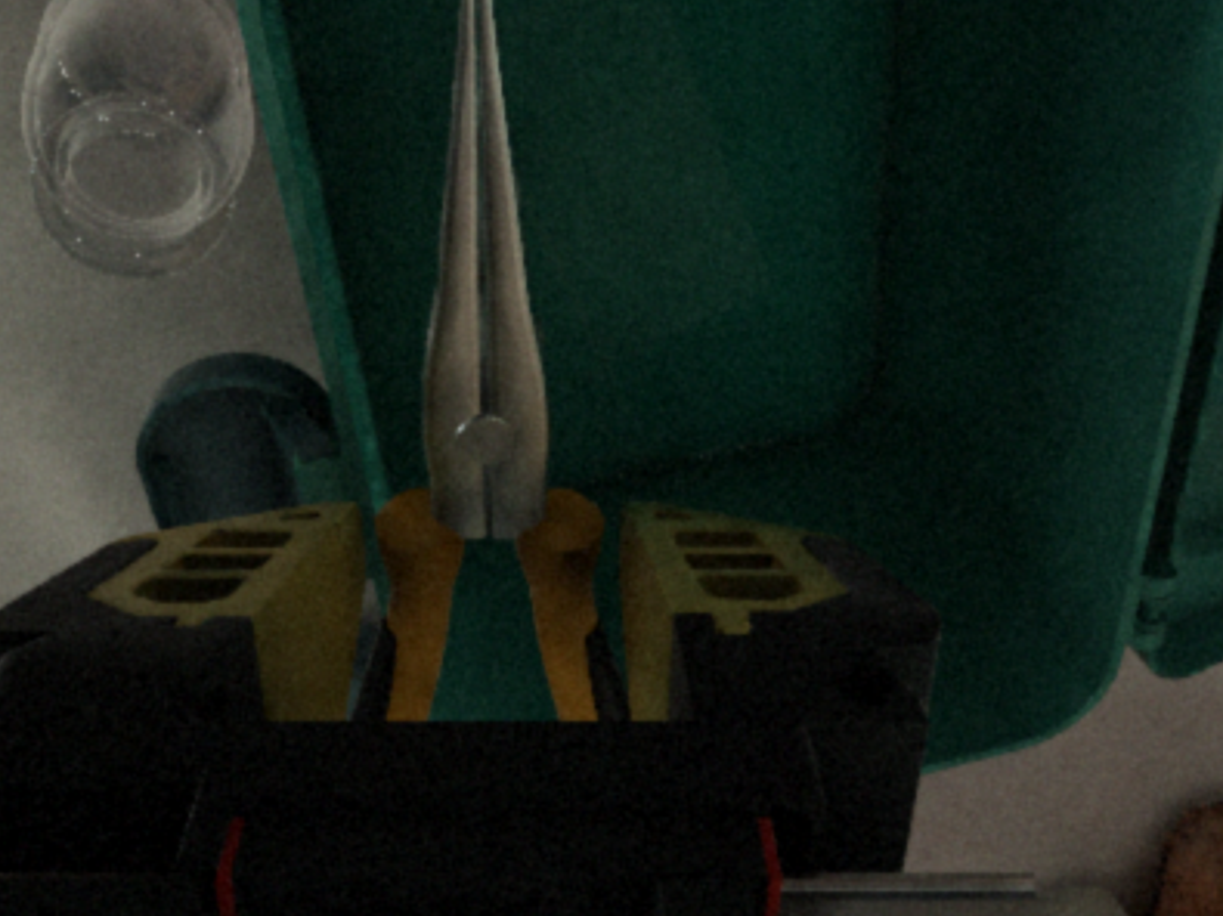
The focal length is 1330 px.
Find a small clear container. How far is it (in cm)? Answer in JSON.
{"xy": [128, 122], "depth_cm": 22.7}
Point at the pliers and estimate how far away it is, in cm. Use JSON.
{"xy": [496, 394], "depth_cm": 16.9}
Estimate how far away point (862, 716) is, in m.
0.115
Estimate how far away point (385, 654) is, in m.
0.196
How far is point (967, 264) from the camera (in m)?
0.320
